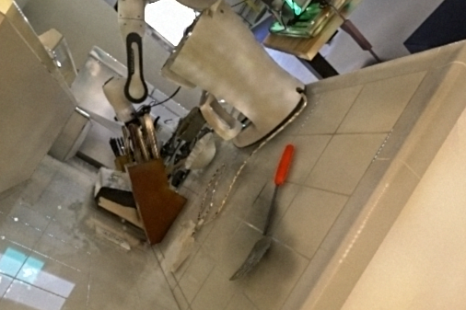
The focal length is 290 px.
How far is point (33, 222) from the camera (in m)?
0.646
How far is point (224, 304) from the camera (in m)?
0.547
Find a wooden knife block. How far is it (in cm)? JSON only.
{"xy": [160, 218], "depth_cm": 98.4}
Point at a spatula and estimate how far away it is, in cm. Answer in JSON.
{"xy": [258, 246], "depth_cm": 54.7}
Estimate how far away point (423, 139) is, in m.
0.397
